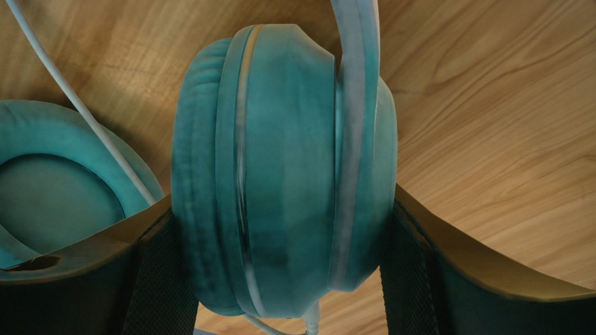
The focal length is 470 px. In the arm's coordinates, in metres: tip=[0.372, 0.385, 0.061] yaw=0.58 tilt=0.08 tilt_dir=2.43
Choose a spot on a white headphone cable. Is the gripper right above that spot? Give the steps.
White headphone cable: pixel (43, 53)
Spot straight below the gripper: (300, 82)
Error right in the image ≈ -0.084 m
Error up in the image ≈ 0.017 m
Image right, in the arm's axes = (cos(yaw), sin(yaw)) = (cos(0.58), sin(0.58)) = (0.836, 0.548)
Image up, in the arm's axes = (-sin(yaw), cos(yaw)) = (-0.548, 0.836)
Move = error right × image right + error up × image up = -0.084 × (0.836, 0.548) + 0.017 × (-0.548, 0.836) = (-0.080, -0.032) m
Target = tip + move = (0.372, 0.385) + (-0.080, -0.032) = (0.292, 0.353) m
Distance to move = √((-0.080)² + (-0.032)²) = 0.086 m
Lined up (within 0.02 m)? 0.086 ≥ 0.02, so no
